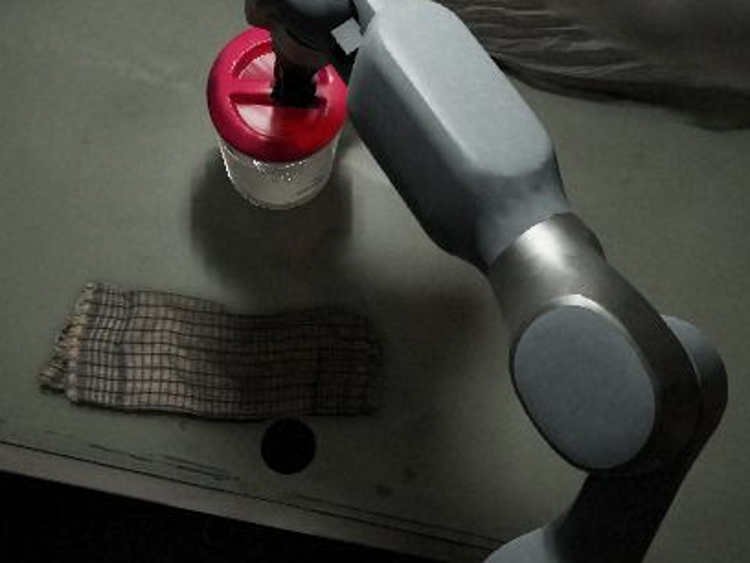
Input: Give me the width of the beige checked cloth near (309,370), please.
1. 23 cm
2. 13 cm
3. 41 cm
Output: 2
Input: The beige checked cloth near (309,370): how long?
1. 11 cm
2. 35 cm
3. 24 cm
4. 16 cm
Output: 2
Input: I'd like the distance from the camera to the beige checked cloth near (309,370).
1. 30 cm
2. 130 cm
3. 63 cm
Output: 2
